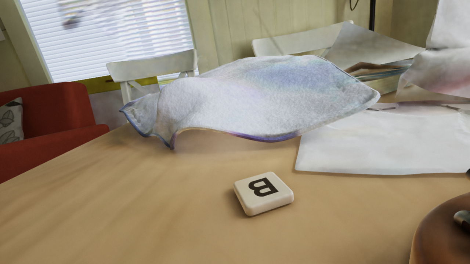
farther one between the chair near (x=130, y=72) and the letter tile ... chair
the letter tile - width (mm) ... 19
